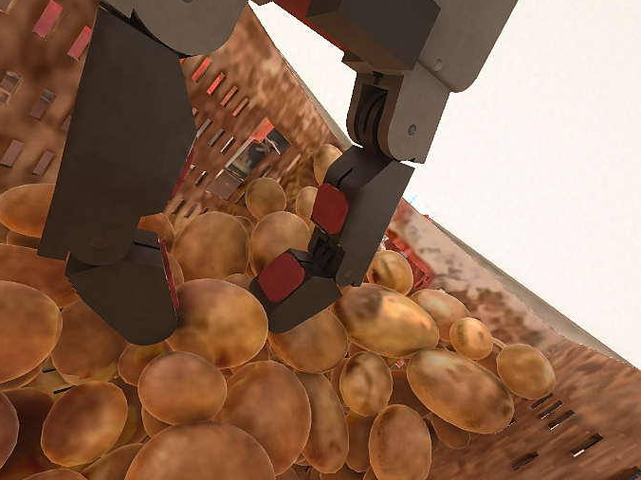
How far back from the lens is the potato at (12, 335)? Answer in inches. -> 5.0 inches.
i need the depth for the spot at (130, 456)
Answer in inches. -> 5.8 inches.
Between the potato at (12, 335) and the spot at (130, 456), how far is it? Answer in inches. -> 3.3 inches.
